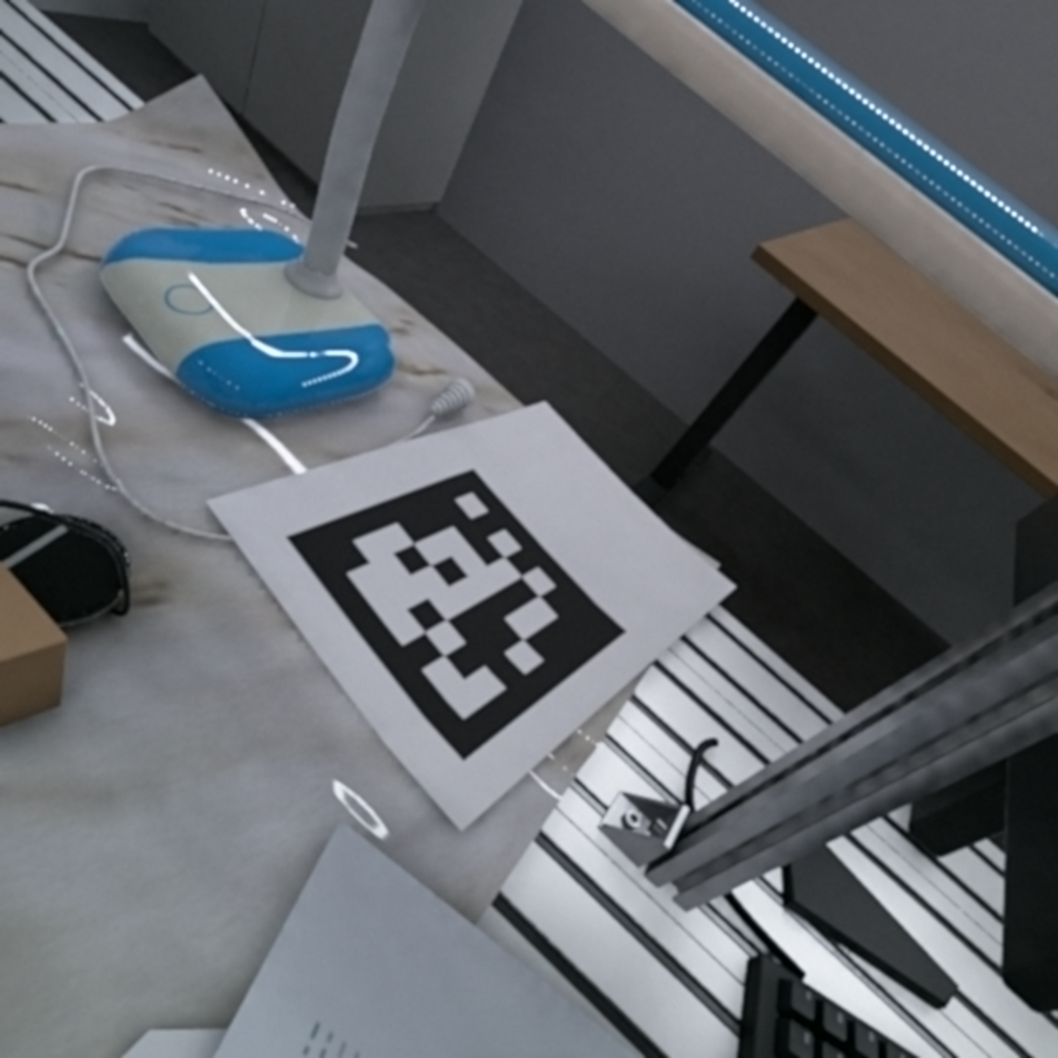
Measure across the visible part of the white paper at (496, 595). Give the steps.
True size ≈ 21.8 cm
Edges: (370, 453), (598, 708)
Apparent size = √((598 − 370)² + (708 − 453)²) = 342 px
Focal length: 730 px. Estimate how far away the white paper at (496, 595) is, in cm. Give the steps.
Distance from the camera = focal length × true size ÷ apparent size = 730 × 21.8 ÷ 342 = 46.5 cm
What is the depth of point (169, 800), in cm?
30.3
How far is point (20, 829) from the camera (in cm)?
27.4
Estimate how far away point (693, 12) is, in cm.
31.5
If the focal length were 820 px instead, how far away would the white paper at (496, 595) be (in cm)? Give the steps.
Distance from the camera = focal length × true size ÷ apparent size = 820 × 21.8 ÷ 342 = 52.3 cm
